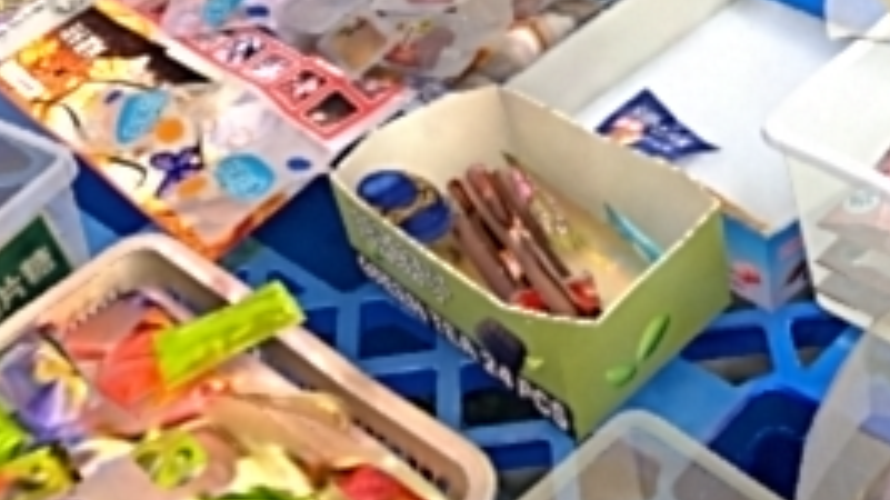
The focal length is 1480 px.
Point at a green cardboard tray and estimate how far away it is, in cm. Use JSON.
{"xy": [605, 375], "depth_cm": 85.5}
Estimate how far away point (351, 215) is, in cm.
97.5
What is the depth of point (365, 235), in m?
0.974
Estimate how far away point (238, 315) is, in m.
0.888
